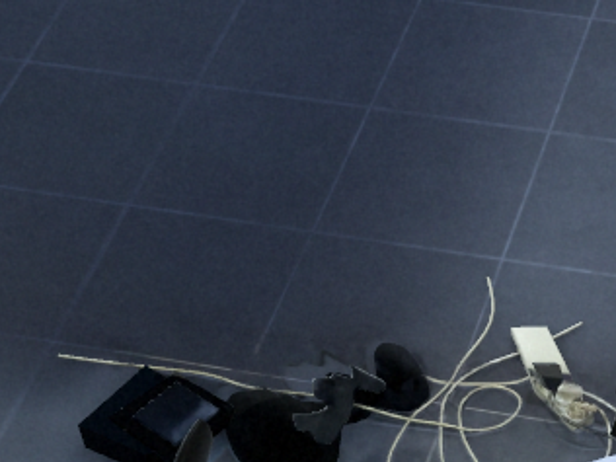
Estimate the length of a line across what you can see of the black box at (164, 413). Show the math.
Actual size ≈ 20.9 cm
Endpoints: (113, 459), (197, 386)
Size in pixels = √((197 - 113)² + (459 - 386)²) = 111 px
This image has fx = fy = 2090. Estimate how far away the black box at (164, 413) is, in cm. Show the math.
Distance from the camera = focal length × actual size / size in pixels = 2090 × 20.9 / 111 = 393.5 cm
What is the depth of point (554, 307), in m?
4.23
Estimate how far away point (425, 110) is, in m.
4.65
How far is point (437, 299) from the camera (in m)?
4.25
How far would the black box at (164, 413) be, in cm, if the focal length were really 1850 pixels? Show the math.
Distance from the camera = focal length × actual size / size in pixels = 1850 × 20.9 / 111 = 348.3 cm
